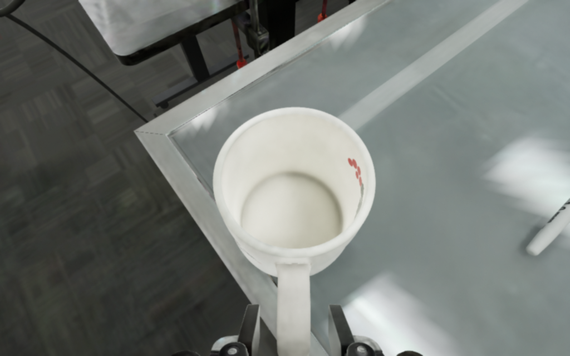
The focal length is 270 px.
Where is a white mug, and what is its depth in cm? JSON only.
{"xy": [276, 178], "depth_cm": 25.2}
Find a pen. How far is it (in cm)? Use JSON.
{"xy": [561, 217], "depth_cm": 23.4}
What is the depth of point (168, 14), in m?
0.371
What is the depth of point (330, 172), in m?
0.219
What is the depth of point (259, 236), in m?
0.232
